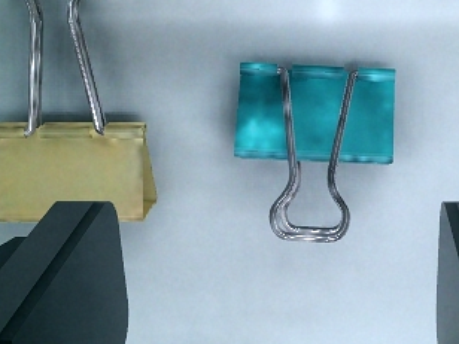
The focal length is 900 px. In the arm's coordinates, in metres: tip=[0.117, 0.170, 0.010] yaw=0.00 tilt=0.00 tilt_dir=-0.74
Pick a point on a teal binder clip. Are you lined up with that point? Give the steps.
Teal binder clip: at (324, 96)
Going straight down, the gripper lands at: (303, 121)
Error right in the image ≈ 0.004 m
Error up in the image ≈ 0.004 m
Image right, in the arm's axes = (cos(yaw), sin(yaw)) = (cos(0.00), sin(0.00)) = (1.000, 0.000)
Image up, in the arm's axes = (-sin(yaw), cos(yaw)) = (0.000, 1.000)
Move = error right * image right + error up * image up = 0.004 * (1.000, 0.000) + 0.004 * (0.000, 1.000) = (0.004, 0.004) m
Goal = tip + move = (0.117, 0.170) + (0.004, 0.004) = (0.121, 0.174) m
Distance to move = sqrt(0.004^2 + 0.004^2) = 0.006 m
Lined up (within 0.02 m)? 0.006 < 0.02, so yes
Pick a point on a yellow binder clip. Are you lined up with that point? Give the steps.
Yellow binder clip: at (82, 167)
Going straight down, the gripper lands at: (303, 121)
Error right in the image ≈ -0.046 m
Error up in the image ≈ -0.011 m
Image right, in the arm's axes = (cos(yaw), sin(yaw)) = (cos(0.00), sin(0.00)) = (1.000, 0.000)
Image up, in the arm's axes = (-sin(yaw), cos(yaw)) = (0.000, 1.000)
Move = error right * image right + error up * image up = -0.046 * (1.000, 0.000) + (-0.011) * (0.000, 1.000) = (-0.046, -0.011) m
Goal = tip + move = (0.117, 0.170) + (-0.046, -0.011) = (0.071, 0.159) m
Distance to move = sqrt((-0.046)^2 + (-0.011)^2) = 0.047 m
Lined up (within 0.02 m)? 0.047 >= 0.02, so no
